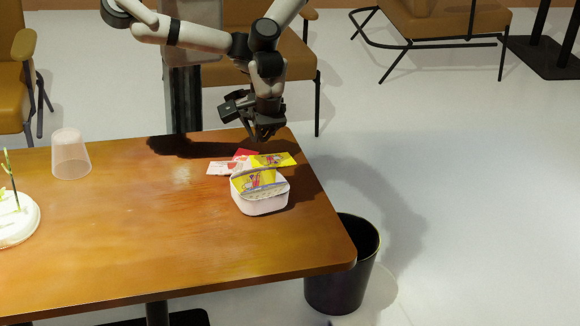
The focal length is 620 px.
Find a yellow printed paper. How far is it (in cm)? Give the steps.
Position in the image: (284, 157)
Edges: (250, 162), (292, 158)
Apparent size = sqrt((292 - 250)^2 + (162 - 158)^2) = 42 px
Real size ≈ 11.5 cm
Distance = focal length * real size / apparent size = 620 * 11.5 / 42 = 169.8 cm
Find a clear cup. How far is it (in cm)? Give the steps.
Position in the image: (63, 159)
Edges: (71, 128), (71, 179)
Apparent size = 179 - 128 = 51 px
Real size ≈ 12.8 cm
Distance = focal length * real size / apparent size = 620 * 12.8 / 51 = 155.6 cm
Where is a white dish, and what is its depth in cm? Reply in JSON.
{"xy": [262, 207], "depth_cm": 143.4}
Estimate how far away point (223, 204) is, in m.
1.476
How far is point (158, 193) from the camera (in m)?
1.495
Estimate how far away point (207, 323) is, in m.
1.922
